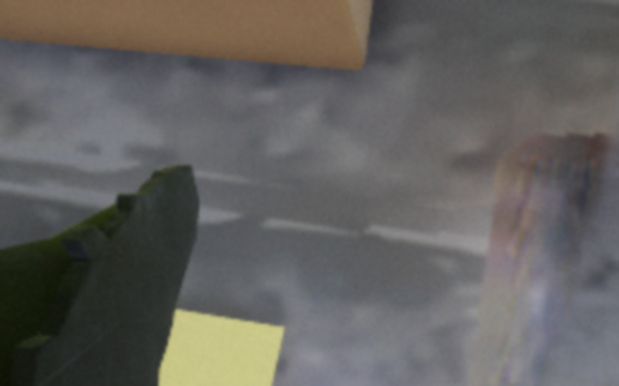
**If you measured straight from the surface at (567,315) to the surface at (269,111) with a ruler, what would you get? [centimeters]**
8.8

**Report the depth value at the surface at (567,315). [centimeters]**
31.5

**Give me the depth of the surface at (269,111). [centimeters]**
33.7

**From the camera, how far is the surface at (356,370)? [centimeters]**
31.8

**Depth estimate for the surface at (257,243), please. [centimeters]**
32.9

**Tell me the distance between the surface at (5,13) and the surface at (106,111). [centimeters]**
3.4

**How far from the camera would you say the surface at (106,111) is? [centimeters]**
34.2

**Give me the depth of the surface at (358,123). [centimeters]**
33.3

